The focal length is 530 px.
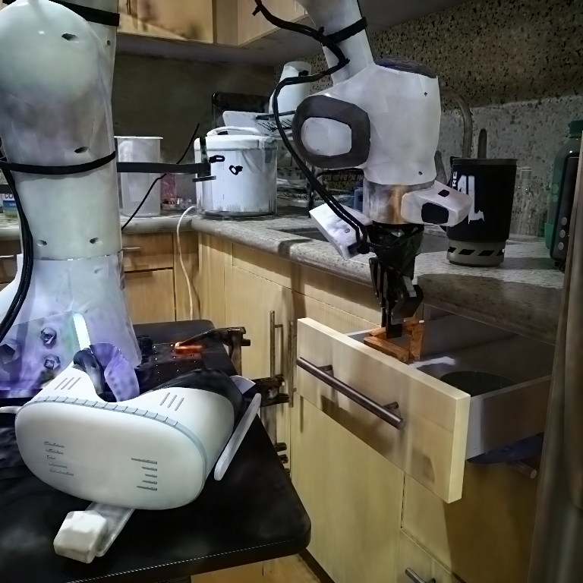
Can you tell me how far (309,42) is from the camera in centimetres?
187.9

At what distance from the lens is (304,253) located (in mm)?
1094

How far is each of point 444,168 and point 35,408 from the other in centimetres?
137.3

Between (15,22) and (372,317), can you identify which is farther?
(372,317)

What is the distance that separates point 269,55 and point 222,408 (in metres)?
1.951

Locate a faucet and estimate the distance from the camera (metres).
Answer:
[464, 107], 1.354 metres

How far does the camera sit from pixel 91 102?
50.3cm

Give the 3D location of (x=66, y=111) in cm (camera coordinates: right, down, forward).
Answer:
(-20.8, -16.6, 48.9)

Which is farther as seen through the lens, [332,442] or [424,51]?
[424,51]

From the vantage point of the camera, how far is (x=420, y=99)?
1.897 ft

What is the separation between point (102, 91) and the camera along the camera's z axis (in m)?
0.517

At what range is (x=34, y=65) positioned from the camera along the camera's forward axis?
454mm

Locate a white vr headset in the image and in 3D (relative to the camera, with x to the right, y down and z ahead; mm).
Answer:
(69, 450), at (-171, 123, 410)

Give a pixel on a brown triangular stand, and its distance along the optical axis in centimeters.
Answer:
(379, 345), 72.8 centimeters

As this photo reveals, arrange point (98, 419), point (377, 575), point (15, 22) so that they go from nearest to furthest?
point (98, 419) < point (15, 22) < point (377, 575)

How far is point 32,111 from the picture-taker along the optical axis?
0.483 meters

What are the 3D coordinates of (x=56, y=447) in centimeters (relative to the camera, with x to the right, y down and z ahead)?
(-18.2, 12.1, 41.2)

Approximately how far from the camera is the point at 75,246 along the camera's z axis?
0.567 metres

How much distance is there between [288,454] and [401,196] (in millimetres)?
884

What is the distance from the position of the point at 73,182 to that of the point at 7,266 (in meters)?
1.090
